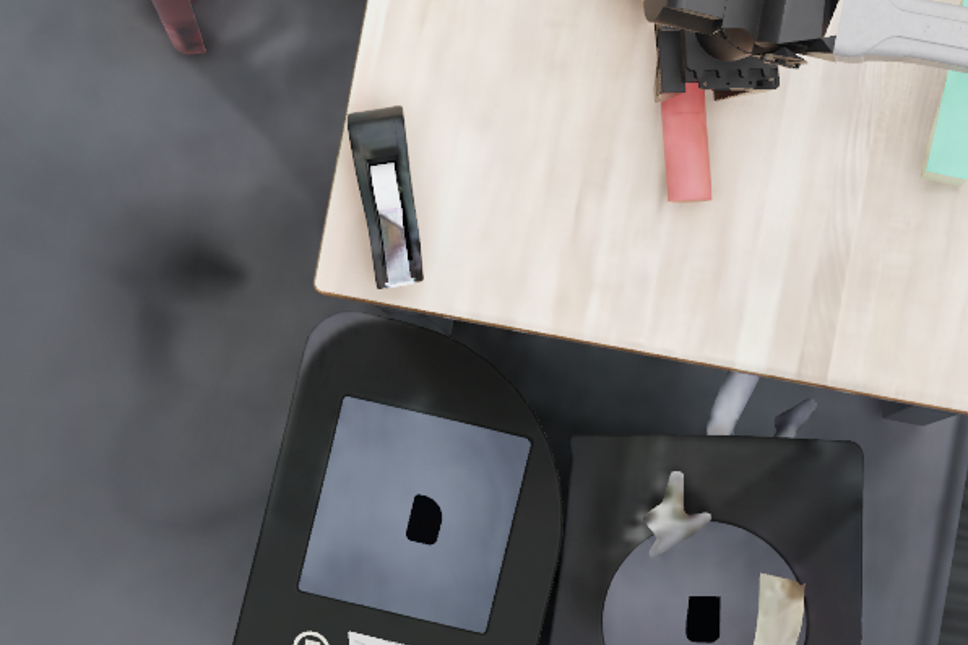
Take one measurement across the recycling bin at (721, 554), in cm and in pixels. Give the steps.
True size ~ 29.8 cm
Edges: (550, 631), (862, 636)
Apparent size = sqrt((862 - 550)**2 + (636 - 631)**2) = 312 px
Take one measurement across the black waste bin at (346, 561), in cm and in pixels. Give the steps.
True size ~ 28.1 cm
Edges: (265, 512), (553, 581)
Apparent size = sqrt((553 - 265)**2 + (581 - 512)**2) = 296 px
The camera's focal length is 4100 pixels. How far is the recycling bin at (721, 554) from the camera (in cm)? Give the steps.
Distance from the camera = focal length * true size / apparent size = 4100 * 29.8 / 312 = 391.6 cm
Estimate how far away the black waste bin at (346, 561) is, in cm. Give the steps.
Distance from the camera = focal length * true size / apparent size = 4100 * 28.1 / 296 = 389.2 cm
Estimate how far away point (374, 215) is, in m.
3.41
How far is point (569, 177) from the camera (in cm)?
346.9
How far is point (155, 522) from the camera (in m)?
4.41
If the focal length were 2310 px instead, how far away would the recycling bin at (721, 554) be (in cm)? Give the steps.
Distance from the camera = focal length * true size / apparent size = 2310 * 29.8 / 312 = 220.6 cm
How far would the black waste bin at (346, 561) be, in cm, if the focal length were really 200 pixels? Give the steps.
Distance from the camera = focal length * true size / apparent size = 200 * 28.1 / 296 = 19.0 cm
